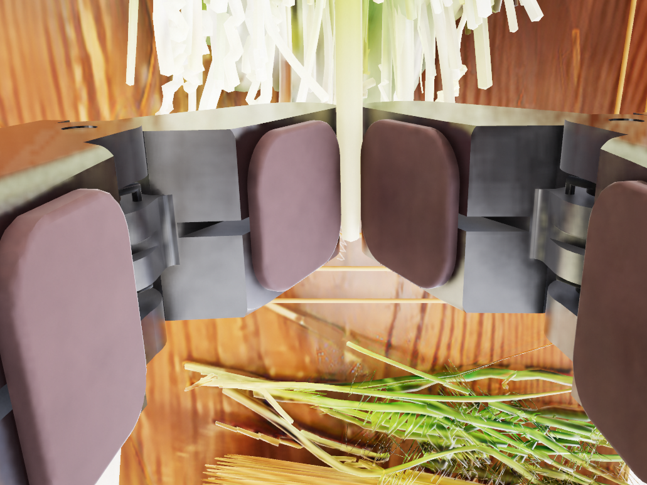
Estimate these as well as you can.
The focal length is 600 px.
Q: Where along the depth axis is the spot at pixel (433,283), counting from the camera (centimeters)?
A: That's 10.8 cm.
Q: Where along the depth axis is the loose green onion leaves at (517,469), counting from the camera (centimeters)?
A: That's 30.2 cm.
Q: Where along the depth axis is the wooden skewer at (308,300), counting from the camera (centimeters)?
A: That's 28.0 cm.
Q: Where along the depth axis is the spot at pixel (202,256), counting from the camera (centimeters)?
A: That's 10.3 cm.
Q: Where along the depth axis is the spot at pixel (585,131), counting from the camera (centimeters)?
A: That's 8.4 cm.
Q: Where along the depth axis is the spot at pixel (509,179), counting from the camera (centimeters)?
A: That's 9.7 cm.
